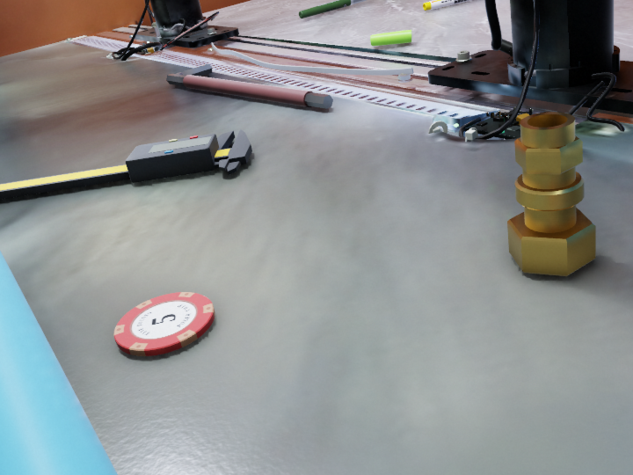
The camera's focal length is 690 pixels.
What's the camera depth reading for the reddish-pink rod at (187, 79)?
Answer:
63.5 cm
How far back from the lens is the spot at pixel (329, 433)?
Answer:
20.8 cm
Work out how far the blue pipe at (36, 454) is from the camera's viewpoint.
Answer:
16.7 cm
Which sits closer to the camera, the spot at pixel (521, 5) or the brass fitting at (549, 179), in this frame?
Answer:
the brass fitting at (549, 179)
camera to the poker chip at (185, 311) distance pls
Answer:
27.7 cm
